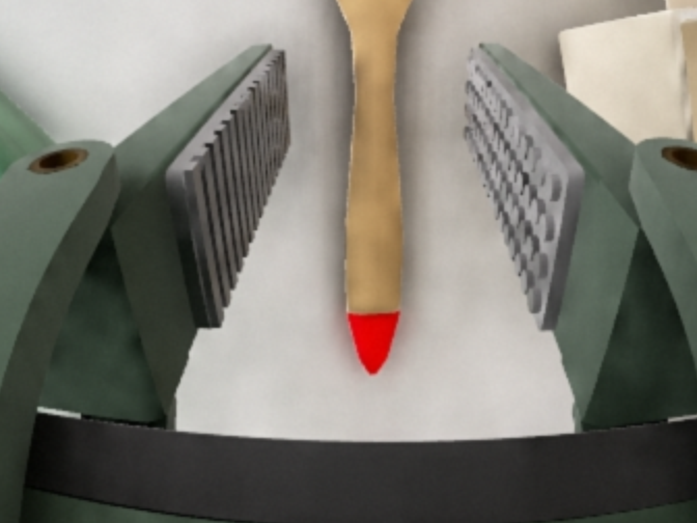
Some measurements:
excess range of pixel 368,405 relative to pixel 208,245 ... 3.8 in
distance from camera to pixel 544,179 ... 2.4 in
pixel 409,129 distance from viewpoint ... 5.6 in
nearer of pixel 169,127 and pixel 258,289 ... pixel 169,127
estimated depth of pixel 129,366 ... 2.1 in
